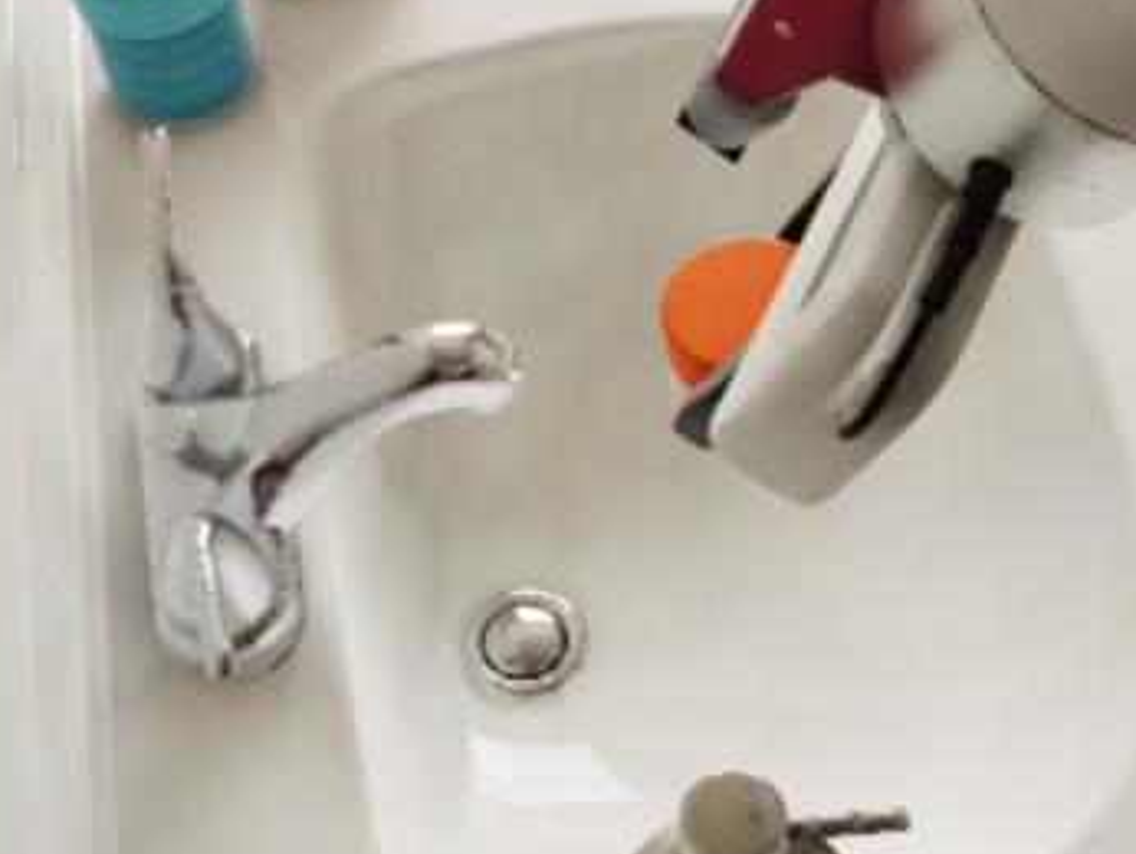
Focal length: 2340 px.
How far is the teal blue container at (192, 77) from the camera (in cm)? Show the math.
Actual size ≈ 6.3 cm
Opposite edges: (106, 82), (255, 39)
Apparent size = √((255 - 106)² + (82 - 39)²) = 155 px
Distance = focal length × actual size / apparent size = 2340 × 6.3 / 155 = 95.1 cm
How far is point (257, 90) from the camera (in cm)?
96.2
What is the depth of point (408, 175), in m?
0.983
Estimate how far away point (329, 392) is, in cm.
79.8
